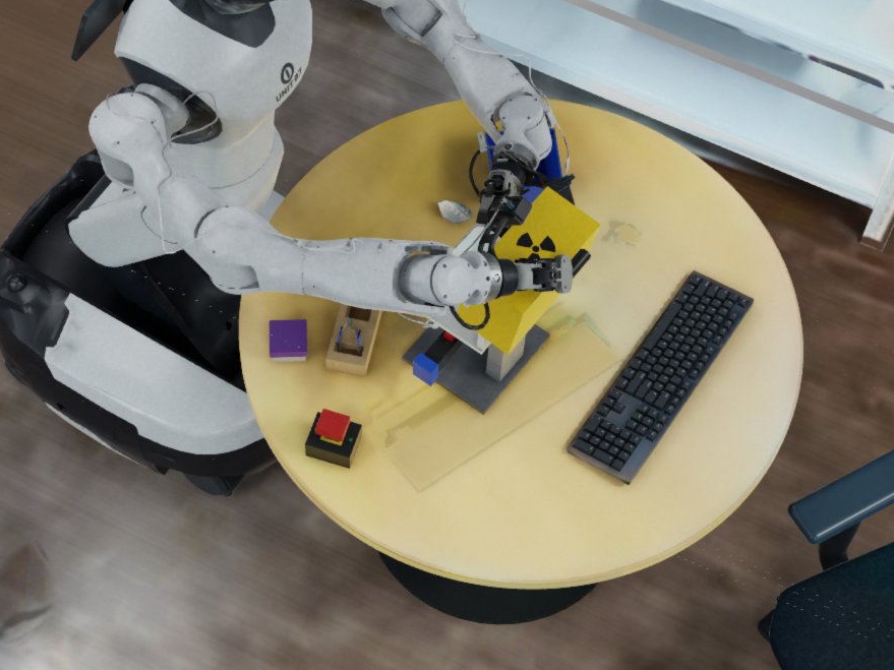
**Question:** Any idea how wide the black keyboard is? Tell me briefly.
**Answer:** Probably around 0.13 m.

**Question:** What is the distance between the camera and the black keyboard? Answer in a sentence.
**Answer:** It's about 3.38 m away.

